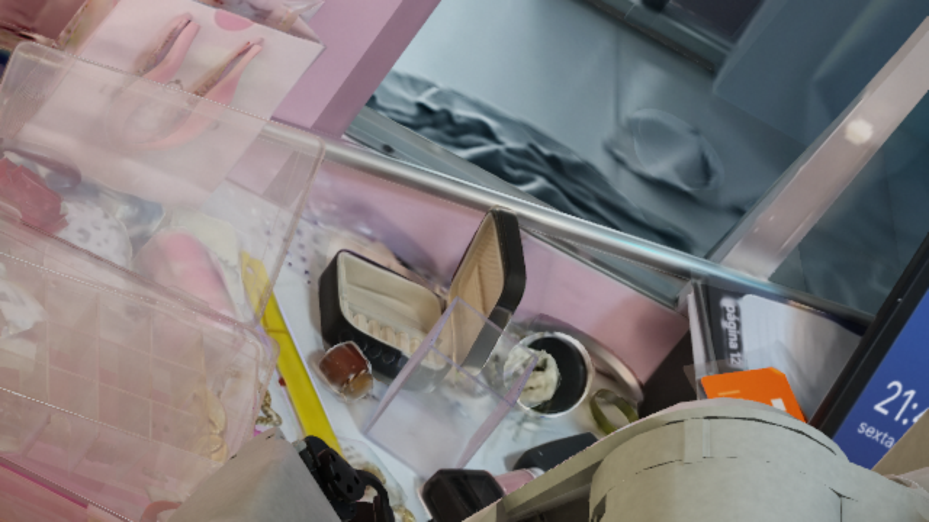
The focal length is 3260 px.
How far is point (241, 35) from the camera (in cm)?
236.1
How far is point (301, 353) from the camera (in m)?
2.455
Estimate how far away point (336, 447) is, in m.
2.392
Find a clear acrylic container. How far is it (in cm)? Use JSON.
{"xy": [428, 411], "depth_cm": 240.9}
